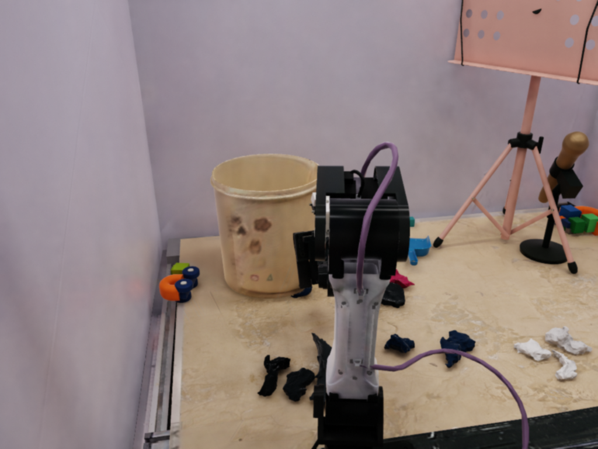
Depth-wise, which is further back, the spot at (193, 316) or the small black twisted scrap at (270, 380)?
The spot at (193, 316) is the farther one.
What's the range from the camera to the pink tripod stand at (527, 23)?
Approximately 108.6 centimetres.
So which is further, the white scrap at (566, 344) or the spot at (532, 185)?
The spot at (532, 185), I'd say.
